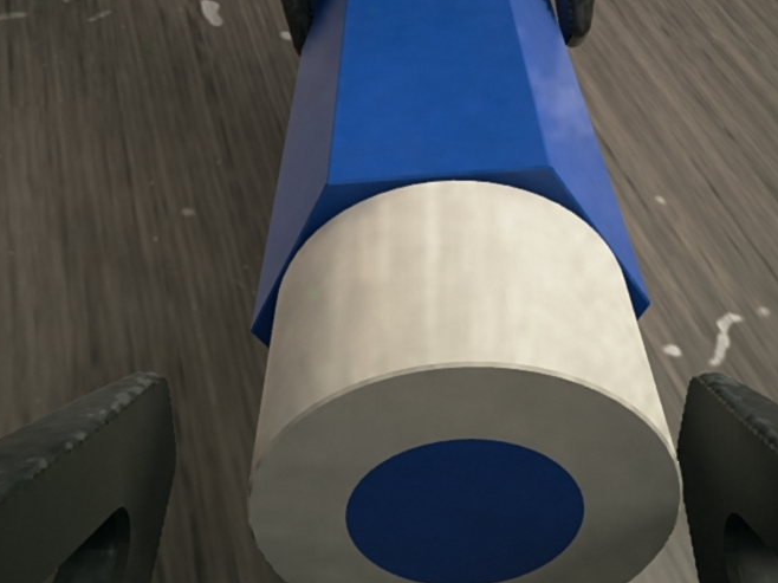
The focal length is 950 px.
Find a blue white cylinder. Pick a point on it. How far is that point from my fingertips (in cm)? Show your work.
Where the fingertips would meet: pixel (428, 418), depth ≈ 11.2 cm
Blue white cylinder: pixel (406, 454), depth ≈ 8.3 cm
Forward = object depth - fingertip depth = 8.3 - 11.2 = -2.9 cm
Right of the fingertips ≈ -0.2 cm
Down from the fingertips ≈ -0.4 cm
Straight-line distance = √(forward² + right² + down²) = √((-2.9)² + (-0.2)² + (-0.4)²) = 2.9 cm
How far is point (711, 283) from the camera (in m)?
0.231
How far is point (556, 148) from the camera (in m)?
0.105
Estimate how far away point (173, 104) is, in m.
0.240
